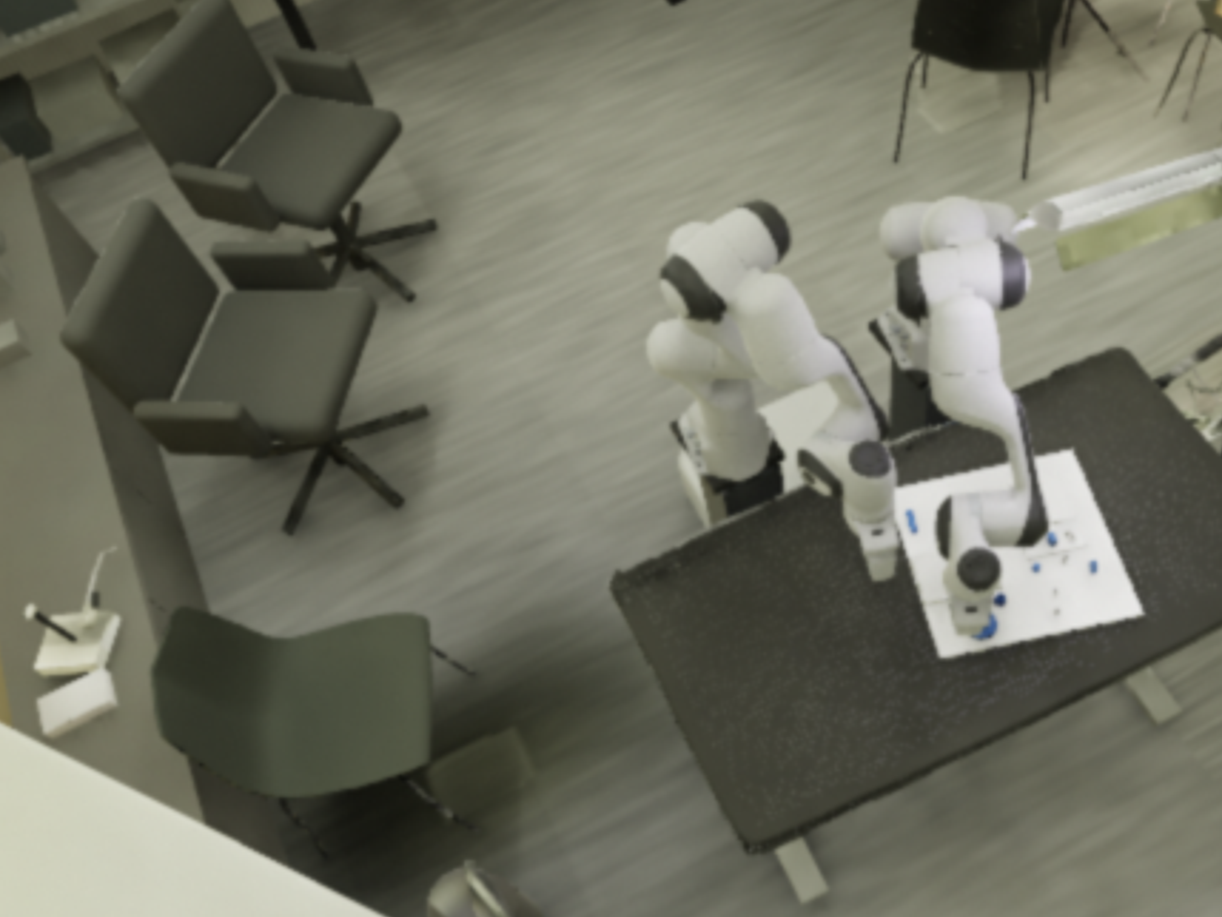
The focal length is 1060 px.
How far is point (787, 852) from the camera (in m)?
2.532
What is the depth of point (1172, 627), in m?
1.932
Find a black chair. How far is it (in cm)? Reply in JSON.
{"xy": [961, 12], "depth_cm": 308.4}
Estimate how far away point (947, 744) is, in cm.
187.8
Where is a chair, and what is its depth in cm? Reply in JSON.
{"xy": [354, 670], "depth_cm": 249.6}
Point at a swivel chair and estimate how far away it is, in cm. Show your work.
Position in the image: (291, 354)
Edges: (194, 455), (325, 268)
Apparent span = √((325 − 194)² + (455 − 268)²) = 228 px
True span ≈ 64.8 cm
Distance from the camera = focal length × true span / apparent span = 1060 × 64.8 / 228 = 301.3 cm
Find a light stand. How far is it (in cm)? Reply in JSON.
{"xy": [1109, 240], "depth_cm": 140.2}
